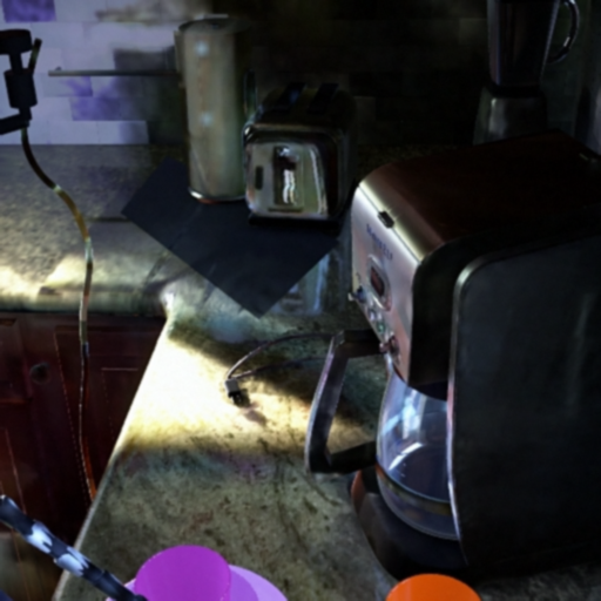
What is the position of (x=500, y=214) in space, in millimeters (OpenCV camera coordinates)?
(151, -65, 706)

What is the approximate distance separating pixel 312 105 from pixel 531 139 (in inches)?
27.97

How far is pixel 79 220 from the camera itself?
106.2 cm

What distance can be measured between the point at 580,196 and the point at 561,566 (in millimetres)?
356

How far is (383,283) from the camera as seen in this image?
76.1 centimetres

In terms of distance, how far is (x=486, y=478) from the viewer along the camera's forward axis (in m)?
0.78

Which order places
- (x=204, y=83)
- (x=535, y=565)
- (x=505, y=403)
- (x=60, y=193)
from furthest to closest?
(x=204, y=83), (x=60, y=193), (x=535, y=565), (x=505, y=403)

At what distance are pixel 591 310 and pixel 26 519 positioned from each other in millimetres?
466

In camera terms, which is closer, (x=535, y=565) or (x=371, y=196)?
(x=371, y=196)

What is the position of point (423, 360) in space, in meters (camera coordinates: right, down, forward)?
(0.096, 0.047, 0.732)

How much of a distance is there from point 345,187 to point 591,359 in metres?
0.81

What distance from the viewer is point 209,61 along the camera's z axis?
1.49 meters

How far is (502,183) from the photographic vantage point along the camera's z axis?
74.9cm

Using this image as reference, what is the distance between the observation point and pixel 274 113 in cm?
147.3

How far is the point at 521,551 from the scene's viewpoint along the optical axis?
835mm

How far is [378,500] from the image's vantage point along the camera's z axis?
0.91 metres

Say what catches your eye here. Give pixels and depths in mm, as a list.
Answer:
- toaster [313,190]: 1457 mm
- paper towel roll [207,147]: 1568 mm
- blender jug [528,28]: 1554 mm

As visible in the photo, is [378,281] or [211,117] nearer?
[378,281]
